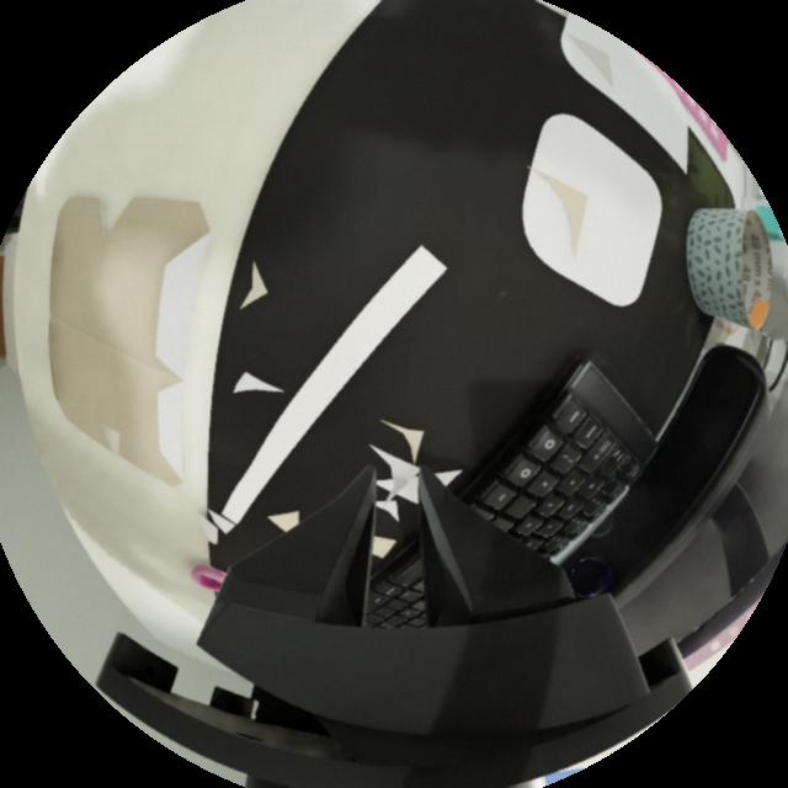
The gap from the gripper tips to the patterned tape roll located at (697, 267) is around 21.5 centimetres.
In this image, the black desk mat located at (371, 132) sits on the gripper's left.
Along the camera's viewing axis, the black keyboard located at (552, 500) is 14.1 centimetres out.
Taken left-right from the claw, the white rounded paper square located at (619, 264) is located 11.2 centimetres to the right.
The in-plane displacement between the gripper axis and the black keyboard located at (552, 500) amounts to 8.9 centimetres to the right and 3.6 centimetres down.
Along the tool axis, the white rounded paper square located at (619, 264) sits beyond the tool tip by 3.4 centimetres.
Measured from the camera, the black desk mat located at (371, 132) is 8.5 centimetres away.
